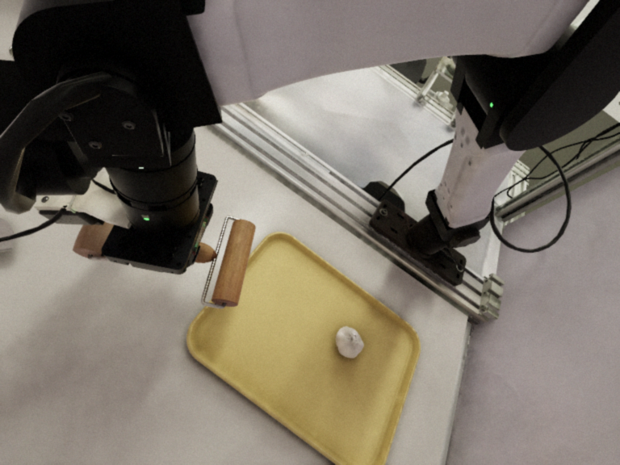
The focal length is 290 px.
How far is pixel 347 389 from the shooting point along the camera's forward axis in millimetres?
405

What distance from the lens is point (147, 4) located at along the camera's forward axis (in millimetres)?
95

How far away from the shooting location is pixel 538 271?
20.15 inches

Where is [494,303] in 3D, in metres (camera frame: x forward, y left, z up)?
(0.534, -0.339, -0.130)

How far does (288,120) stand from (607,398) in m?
0.620

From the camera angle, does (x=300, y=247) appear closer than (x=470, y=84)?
No

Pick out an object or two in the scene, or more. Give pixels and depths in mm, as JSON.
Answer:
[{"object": "wooden double-ended rolling pin", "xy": [230, 273], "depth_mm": 329}, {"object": "white dough bun", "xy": [349, 337], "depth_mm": 413}]

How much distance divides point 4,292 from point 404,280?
0.554 m

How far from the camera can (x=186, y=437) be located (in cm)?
32.5

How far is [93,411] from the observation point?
0.308 metres

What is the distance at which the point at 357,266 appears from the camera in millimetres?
507

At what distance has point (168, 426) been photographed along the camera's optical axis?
323 millimetres

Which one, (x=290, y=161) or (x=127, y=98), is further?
(x=290, y=161)

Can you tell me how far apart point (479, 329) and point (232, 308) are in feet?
1.486

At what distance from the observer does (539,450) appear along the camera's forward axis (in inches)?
13.20

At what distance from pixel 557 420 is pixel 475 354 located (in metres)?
0.172

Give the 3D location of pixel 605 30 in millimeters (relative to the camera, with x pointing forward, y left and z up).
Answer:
(132, -135, 92)

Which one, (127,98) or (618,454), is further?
(618,454)
